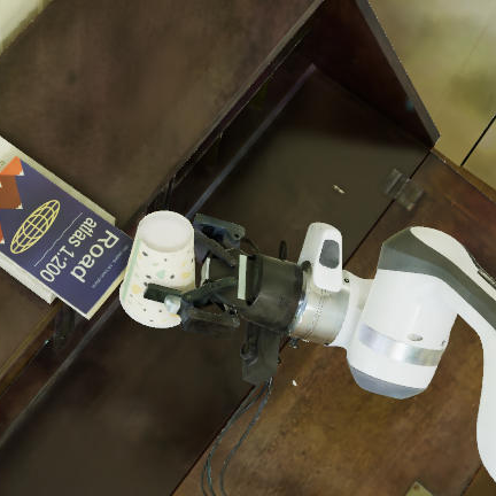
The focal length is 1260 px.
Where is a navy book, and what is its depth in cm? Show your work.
Location: (23, 201)
Endpoints: (23, 270), (76, 199)
Size in the image = √((76 − 23)² + (270 − 199)²) = 89 px
Real size ≈ 10.7 cm
Distance = focal length × real size ÷ size in the image = 1260 × 10.7 ÷ 89 = 151.5 cm
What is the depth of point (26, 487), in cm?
167.7
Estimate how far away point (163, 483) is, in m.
1.704
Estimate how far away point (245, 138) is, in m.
1.894
